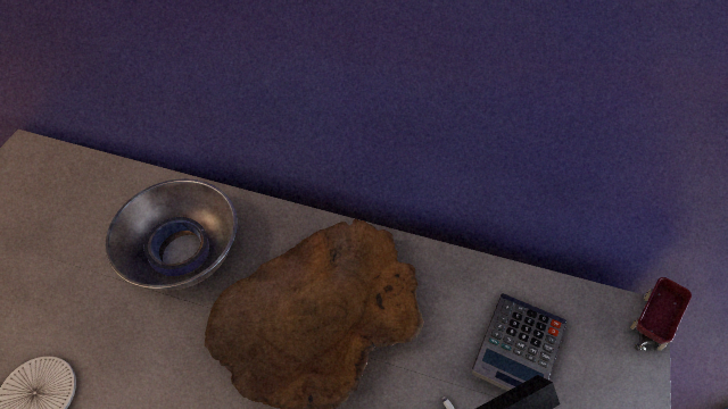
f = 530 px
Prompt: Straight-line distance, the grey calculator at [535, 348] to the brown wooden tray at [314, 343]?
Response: 31.5 cm

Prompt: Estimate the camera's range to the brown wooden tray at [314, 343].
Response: 76.7 cm

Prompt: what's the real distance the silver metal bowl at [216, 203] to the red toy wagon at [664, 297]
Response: 70.5 cm

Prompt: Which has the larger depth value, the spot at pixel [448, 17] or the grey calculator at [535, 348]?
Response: the grey calculator at [535, 348]

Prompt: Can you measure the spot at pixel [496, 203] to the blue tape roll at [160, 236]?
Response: 53.7 cm

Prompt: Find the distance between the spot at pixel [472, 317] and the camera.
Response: 79.8 cm

